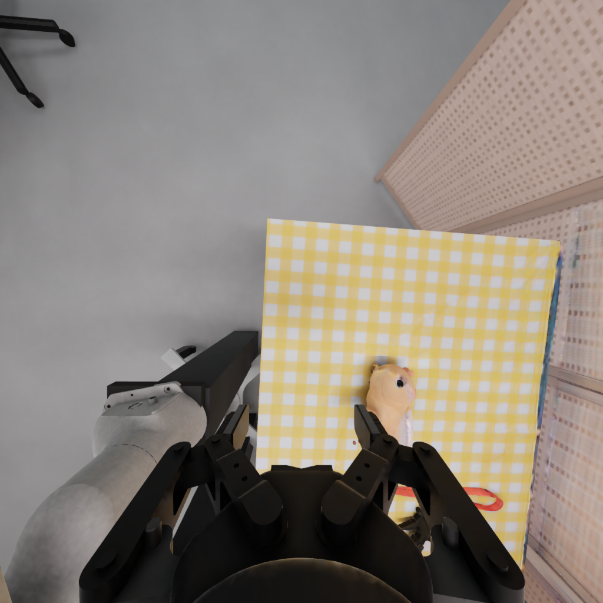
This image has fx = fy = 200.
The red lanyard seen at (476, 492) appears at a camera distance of 51.7 cm.
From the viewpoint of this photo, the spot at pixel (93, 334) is 114.4 cm away.
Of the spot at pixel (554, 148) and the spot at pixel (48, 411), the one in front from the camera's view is the spot at pixel (554, 148).
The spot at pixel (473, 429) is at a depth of 51.6 cm.
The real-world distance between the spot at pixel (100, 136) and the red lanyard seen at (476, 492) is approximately 217.5 cm.
